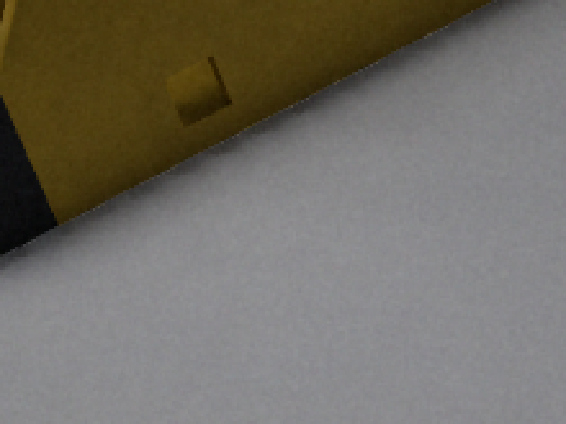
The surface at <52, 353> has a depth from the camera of 0.50 metres.
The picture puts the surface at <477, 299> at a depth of 0.48 metres.
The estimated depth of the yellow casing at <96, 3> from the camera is 0.51 metres.
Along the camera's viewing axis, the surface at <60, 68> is 0.51 metres out.
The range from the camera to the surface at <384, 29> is 0.52 metres.
